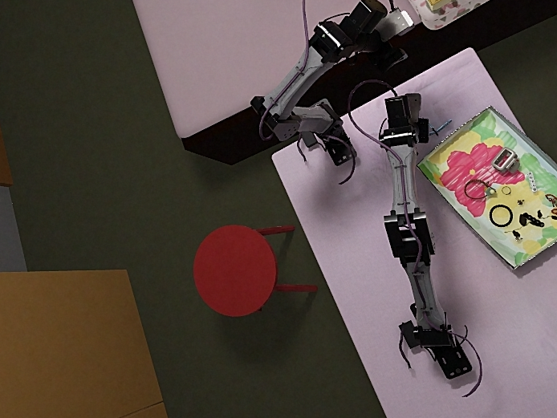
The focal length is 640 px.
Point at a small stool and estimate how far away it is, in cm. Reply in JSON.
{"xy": [231, 287], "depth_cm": 226.7}
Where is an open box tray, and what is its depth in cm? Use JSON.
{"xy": [449, 178], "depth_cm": 173.9}
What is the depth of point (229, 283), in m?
2.27
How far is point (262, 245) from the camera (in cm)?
224.5
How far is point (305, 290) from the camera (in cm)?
247.9
